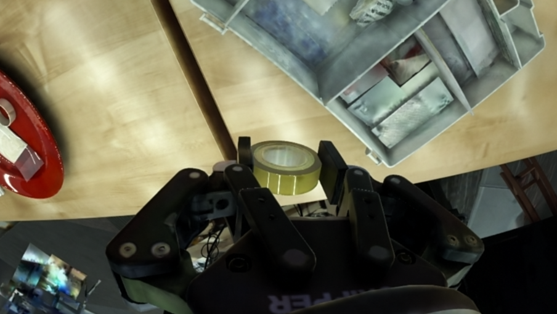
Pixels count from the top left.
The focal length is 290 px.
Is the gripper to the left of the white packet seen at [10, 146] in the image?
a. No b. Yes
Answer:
a
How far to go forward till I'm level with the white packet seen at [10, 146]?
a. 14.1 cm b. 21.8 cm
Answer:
a
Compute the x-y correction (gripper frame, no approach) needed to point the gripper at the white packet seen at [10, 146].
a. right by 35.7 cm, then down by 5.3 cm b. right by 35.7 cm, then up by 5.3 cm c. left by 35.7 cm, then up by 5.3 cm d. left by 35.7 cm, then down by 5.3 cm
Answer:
d
